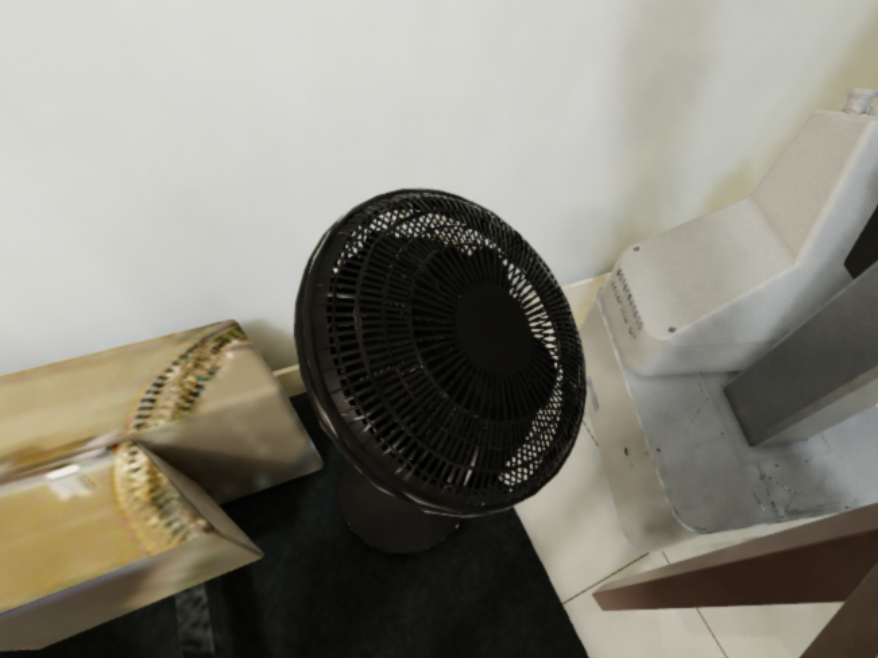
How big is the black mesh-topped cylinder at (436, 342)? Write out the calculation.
Physical size ~ 28.5 cm
Edge pixels: (390, 191), (488, 513)
Size in pixels = sqrt((488 - 390)**2 + (513 - 191)**2) = 337 px
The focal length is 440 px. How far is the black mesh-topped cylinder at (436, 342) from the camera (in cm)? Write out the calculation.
Distance from the camera = focal length * physical size / size in pixels = 440 * 28.5 / 337 = 37.2 cm
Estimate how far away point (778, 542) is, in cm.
40.0
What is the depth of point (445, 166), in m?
0.662
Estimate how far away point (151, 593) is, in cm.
58.9
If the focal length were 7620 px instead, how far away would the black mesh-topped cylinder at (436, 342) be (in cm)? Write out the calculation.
Distance from the camera = focal length * physical size / size in pixels = 7620 * 28.5 / 337 = 644.4 cm
